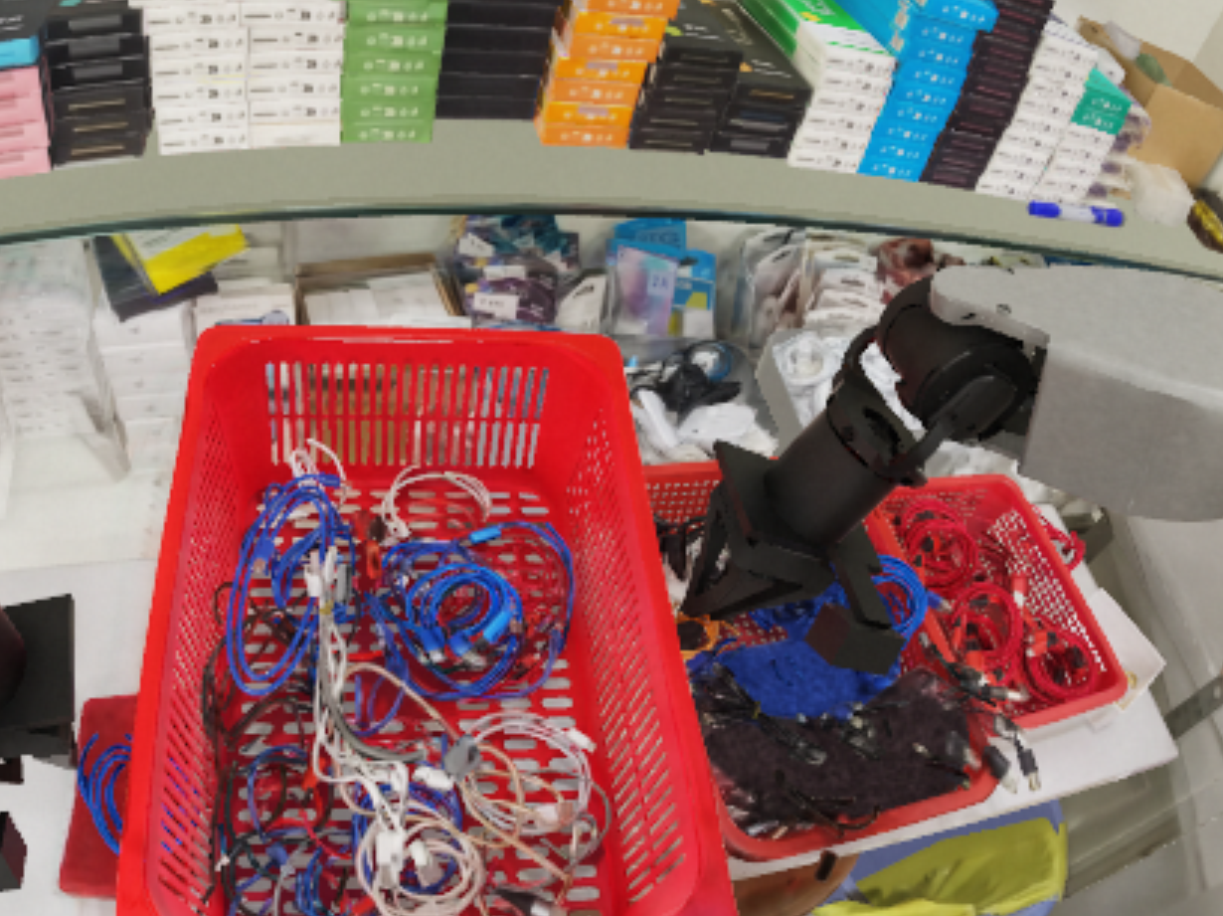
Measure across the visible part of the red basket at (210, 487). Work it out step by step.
True span ≈ 28.0 cm
Edges: (143, 657), (682, 657)
Apparent span = 682 - 143 = 539 px
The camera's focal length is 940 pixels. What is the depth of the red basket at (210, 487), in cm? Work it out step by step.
Distance = focal length · true span / apparent span = 940 · 28.0 / 539 = 48.8 cm
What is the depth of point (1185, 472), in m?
0.378
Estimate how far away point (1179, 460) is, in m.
0.374
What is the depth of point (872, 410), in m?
0.477
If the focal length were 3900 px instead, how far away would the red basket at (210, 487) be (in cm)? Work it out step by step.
Distance = focal length · true span / apparent span = 3900 · 28.0 / 539 = 202.6 cm
